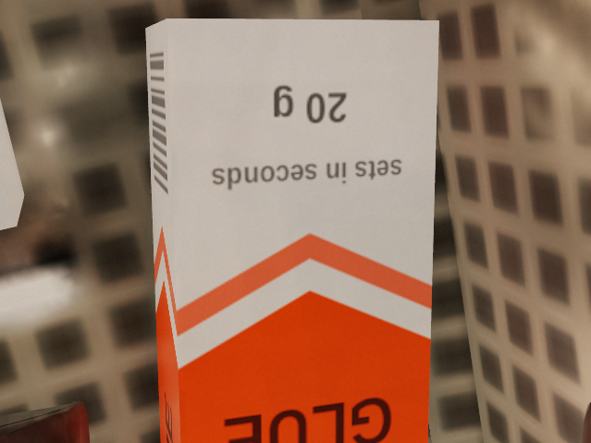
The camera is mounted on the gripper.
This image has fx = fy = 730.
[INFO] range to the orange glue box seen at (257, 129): 9.5 cm
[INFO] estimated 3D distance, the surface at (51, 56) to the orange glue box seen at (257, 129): 3.6 cm
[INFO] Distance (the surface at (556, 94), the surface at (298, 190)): 3.5 cm
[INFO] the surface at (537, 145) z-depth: 9.8 cm
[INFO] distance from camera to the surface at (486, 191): 11.5 cm
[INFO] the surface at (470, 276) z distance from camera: 12.8 cm
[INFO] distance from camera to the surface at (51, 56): 10.7 cm
